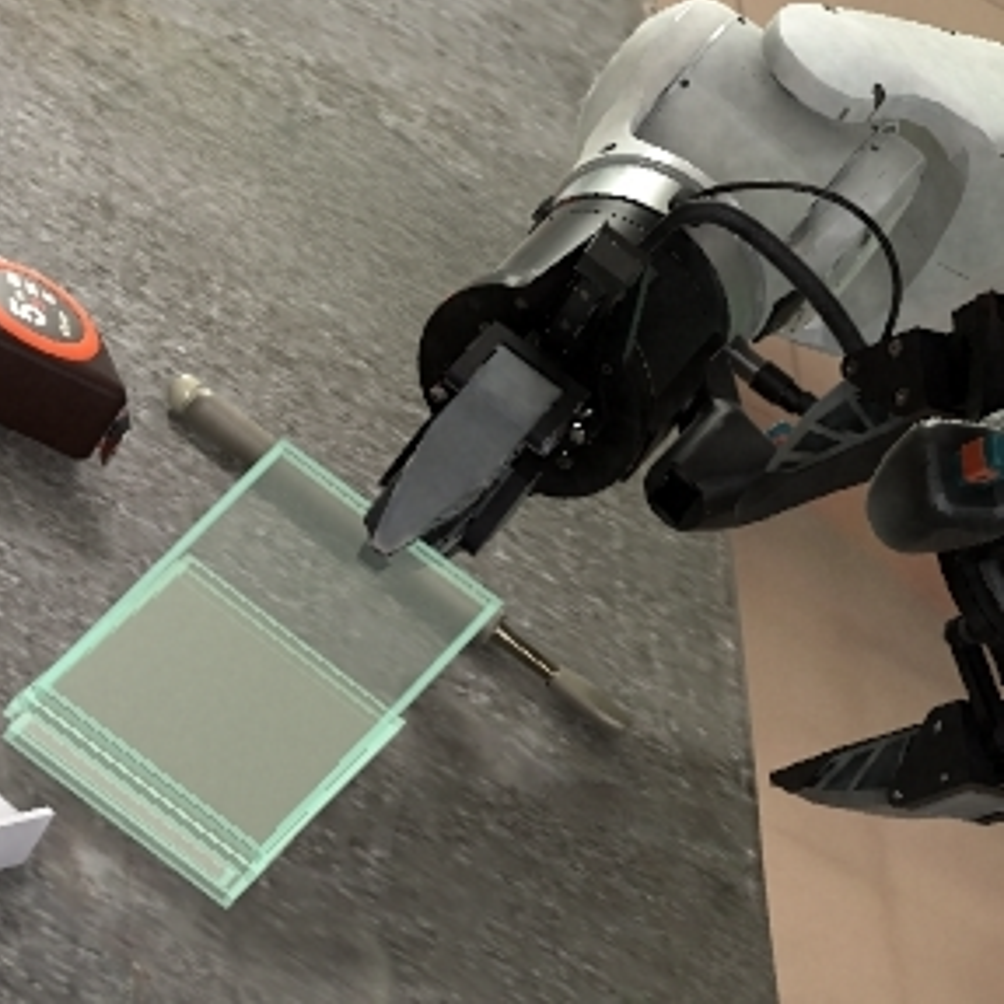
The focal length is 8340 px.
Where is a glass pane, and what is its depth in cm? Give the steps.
Location: (64, 771)
Endpoints: (10, 725), (237, 895)
Apparent span = √((237 − 10)² + (895 − 725)²) = 284 px
Actual span ≈ 8.6 cm
Depth = focal length × actual span / apparent span = 8340 × 8.6 / 284 = 252.5 cm
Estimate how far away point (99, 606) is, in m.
2.650
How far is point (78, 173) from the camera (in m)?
2.917
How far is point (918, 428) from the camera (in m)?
2.295
